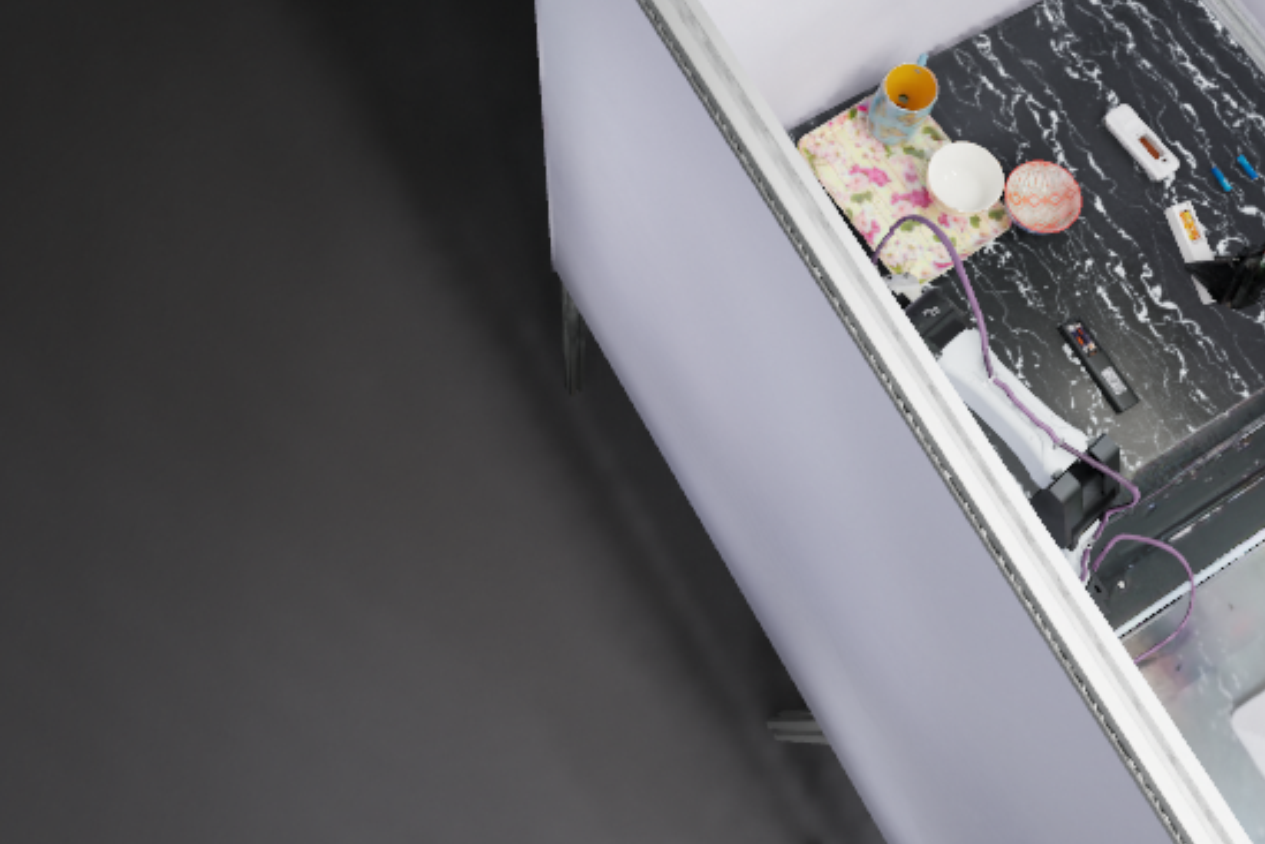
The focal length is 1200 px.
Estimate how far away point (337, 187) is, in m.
2.62
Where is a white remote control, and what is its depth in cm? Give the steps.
Location: (1125, 125)
Opposite edges: (1112, 111), (1170, 175)
Span in the image = √((1170 - 1112)² + (175 - 111)²) = 86 px
Real span ≈ 13.4 cm
Depth = focal length × real span / span in the image = 1200 × 13.4 / 86 = 187.0 cm
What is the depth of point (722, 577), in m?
2.39
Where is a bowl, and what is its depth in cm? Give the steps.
Location: (966, 164)
Opposite edges: (926, 179), (1004, 179)
Span in the image = 1004 - 926 = 78 px
Real span ≈ 11.5 cm
Depth = focal length × real span / span in the image = 1200 × 11.5 / 78 = 176.9 cm
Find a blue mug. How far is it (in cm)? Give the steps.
Location: (890, 123)
Opposite edges: (882, 143), (926, 55)
Span in the image = √((926 - 882)² + (143 - 55)²) = 98 px
Real span ≈ 14.7 cm
Depth = focal length × real span / span in the image = 1200 × 14.7 / 98 = 180.0 cm
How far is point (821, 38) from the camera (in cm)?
166.9
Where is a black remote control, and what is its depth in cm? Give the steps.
Location: (1111, 393)
Opposite edges: (1068, 320), (1128, 407)
Span in the image = √((1128 - 1068)² + (407 - 320)²) = 106 px
Real span ≈ 15.2 cm
Depth = focal length × real span / span in the image = 1200 × 15.2 / 106 = 172.1 cm
